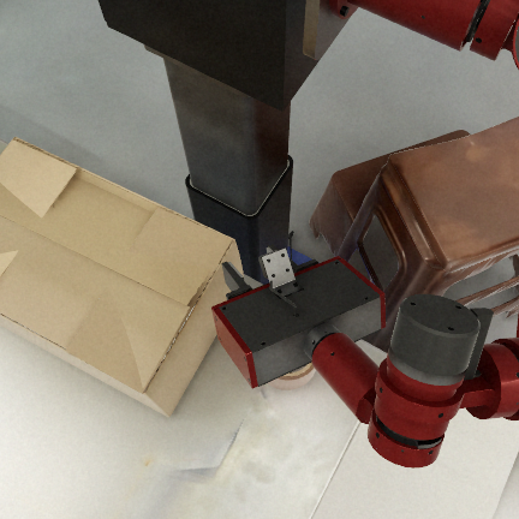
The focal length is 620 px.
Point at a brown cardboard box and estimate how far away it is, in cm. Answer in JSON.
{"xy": [60, 226], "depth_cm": 86.6}
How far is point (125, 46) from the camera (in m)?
2.336
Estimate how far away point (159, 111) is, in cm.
221.5
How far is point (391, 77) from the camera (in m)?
2.303
